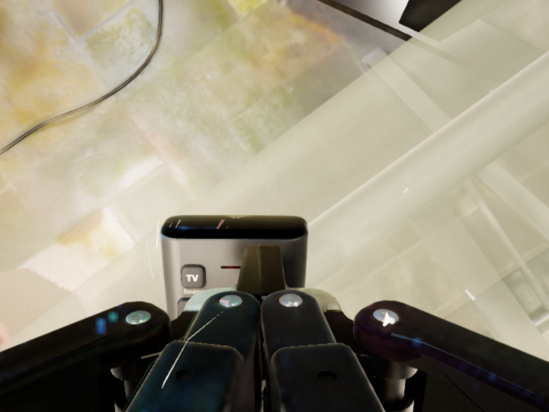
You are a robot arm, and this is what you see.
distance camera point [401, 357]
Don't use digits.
seventy-four millimetres
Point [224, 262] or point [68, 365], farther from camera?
point [224, 262]
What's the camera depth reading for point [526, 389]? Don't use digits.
sixty-two millimetres
